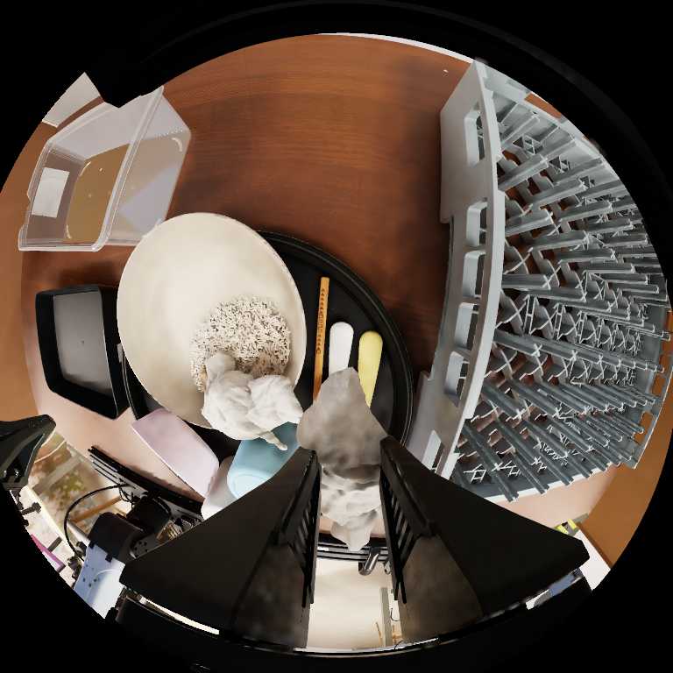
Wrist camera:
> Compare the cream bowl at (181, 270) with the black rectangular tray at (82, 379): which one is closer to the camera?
the cream bowl
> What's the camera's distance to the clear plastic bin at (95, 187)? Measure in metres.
about 0.212 m
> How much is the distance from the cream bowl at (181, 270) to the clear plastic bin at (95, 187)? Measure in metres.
about 0.274 m
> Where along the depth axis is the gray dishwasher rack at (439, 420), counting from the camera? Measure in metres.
about 0.189 m
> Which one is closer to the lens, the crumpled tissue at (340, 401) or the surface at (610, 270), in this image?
the crumpled tissue at (340, 401)
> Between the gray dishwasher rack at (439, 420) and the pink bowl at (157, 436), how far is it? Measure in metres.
about 0.260 m
